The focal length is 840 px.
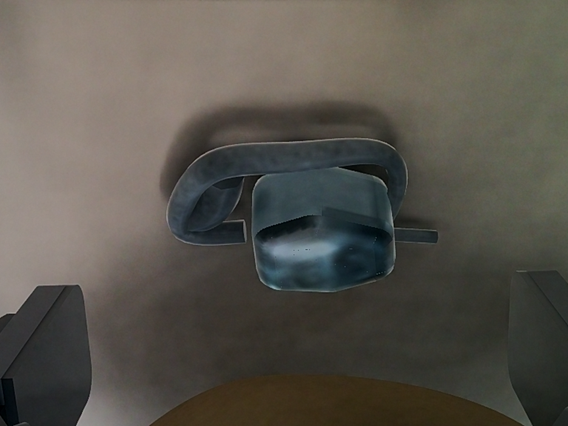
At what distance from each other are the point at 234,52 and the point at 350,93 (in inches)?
1.11

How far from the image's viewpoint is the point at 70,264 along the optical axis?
0.759 feet

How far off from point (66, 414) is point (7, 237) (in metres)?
0.10

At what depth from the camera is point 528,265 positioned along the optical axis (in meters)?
0.23

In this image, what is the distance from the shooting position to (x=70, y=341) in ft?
0.46

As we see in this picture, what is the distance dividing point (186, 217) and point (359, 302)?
68 mm

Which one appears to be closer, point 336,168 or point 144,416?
point 336,168

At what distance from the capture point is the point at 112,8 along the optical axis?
0.566 feet

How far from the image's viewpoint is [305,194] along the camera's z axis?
0.19 m

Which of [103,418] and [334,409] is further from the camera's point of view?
[103,418]

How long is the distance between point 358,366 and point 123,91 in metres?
0.13

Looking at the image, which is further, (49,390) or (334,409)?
(334,409)

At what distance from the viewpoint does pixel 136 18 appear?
6.86 inches

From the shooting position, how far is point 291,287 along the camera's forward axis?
0.20m

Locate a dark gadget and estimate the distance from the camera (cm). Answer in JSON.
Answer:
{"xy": [335, 212], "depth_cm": 19.0}

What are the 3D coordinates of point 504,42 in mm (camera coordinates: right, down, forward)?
(47, -37, 180)

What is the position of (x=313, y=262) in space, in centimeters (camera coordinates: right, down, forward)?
(0.7, 1.2, 19.8)

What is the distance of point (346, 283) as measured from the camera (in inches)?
8.04
